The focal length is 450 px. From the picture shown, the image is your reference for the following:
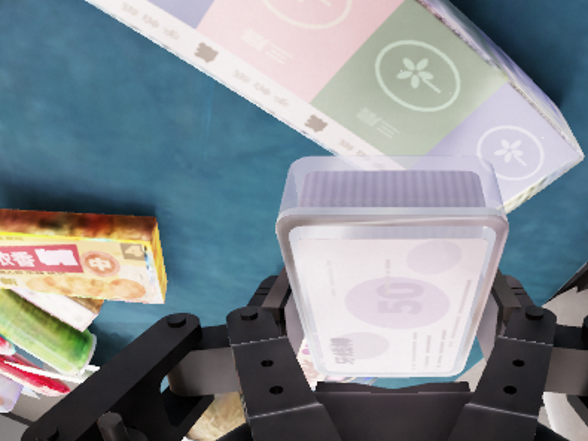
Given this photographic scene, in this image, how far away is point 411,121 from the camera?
177 mm

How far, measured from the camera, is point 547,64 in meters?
0.186

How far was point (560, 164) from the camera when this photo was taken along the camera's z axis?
0.179 metres

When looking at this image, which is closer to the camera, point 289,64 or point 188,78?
point 289,64

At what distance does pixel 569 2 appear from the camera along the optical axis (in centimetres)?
16.0

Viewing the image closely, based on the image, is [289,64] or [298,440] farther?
[289,64]

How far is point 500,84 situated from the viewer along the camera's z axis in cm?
15.7

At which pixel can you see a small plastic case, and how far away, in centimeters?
[378, 291], 12.3 centimeters

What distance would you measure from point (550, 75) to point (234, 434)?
209mm

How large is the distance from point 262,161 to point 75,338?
31.2 centimetres

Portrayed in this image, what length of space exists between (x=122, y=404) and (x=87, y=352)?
40.8cm

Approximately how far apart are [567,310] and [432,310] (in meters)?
0.245

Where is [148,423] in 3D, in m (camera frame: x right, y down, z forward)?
(-0.033, 0.044, 0.090)

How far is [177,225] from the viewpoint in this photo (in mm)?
312

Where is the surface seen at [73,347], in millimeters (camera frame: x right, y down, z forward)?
(-231, 130, 422)

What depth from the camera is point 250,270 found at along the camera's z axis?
0.337 meters

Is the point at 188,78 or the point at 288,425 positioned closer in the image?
the point at 288,425

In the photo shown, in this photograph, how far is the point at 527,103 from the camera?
0.161 metres
